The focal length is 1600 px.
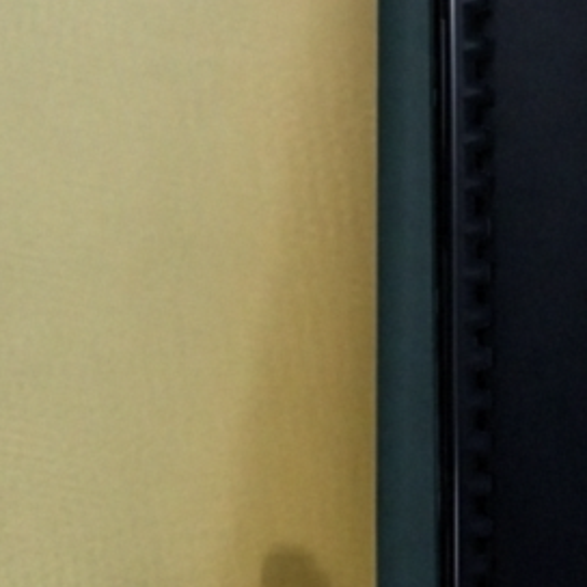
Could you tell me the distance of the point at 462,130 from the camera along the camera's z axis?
0.128 metres

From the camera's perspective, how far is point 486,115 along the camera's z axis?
0.131 m

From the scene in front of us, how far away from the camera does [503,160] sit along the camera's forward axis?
131 mm

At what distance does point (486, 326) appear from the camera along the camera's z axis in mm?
133

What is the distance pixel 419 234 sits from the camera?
12.8 cm

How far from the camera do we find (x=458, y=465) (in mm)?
132

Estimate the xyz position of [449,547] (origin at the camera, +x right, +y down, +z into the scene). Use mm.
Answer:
(13, 21, 134)

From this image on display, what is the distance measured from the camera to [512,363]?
0.134 m

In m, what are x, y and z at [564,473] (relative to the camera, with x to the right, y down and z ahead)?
(0.023, 0.015, 0.135)

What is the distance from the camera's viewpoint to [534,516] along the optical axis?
13.5 centimetres

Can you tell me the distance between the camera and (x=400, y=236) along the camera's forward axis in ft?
0.420

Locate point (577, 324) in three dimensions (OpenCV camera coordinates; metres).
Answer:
(0.024, 0.003, 0.133)
